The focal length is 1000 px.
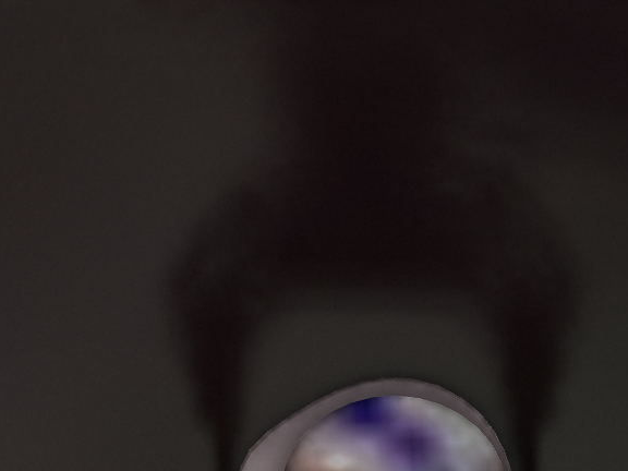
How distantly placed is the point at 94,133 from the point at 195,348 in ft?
0.172

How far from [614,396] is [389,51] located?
0.092 m

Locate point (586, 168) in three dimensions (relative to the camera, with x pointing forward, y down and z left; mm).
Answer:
(207, -14, -56)

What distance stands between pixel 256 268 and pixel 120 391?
44 mm

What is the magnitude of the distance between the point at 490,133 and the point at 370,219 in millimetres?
31

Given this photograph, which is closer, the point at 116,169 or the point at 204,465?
the point at 116,169

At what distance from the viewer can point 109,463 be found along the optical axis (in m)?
0.234

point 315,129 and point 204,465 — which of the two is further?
point 204,465

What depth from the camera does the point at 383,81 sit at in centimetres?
20.3

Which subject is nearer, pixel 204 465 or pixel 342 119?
pixel 342 119

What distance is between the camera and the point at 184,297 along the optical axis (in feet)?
0.720

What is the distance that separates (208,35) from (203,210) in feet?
0.122

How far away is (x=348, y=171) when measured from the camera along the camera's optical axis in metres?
0.209

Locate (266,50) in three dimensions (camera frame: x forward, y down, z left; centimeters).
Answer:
(20.2, -3.7, 1.0)

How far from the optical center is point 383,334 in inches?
8.68

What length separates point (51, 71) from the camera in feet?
0.672

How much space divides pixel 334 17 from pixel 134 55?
0.135ft

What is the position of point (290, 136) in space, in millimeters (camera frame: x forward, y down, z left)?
(207, -20, 5)

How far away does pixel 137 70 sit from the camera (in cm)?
20.4

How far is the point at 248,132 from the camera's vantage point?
0.207 meters

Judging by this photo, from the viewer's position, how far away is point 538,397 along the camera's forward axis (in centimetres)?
22.4
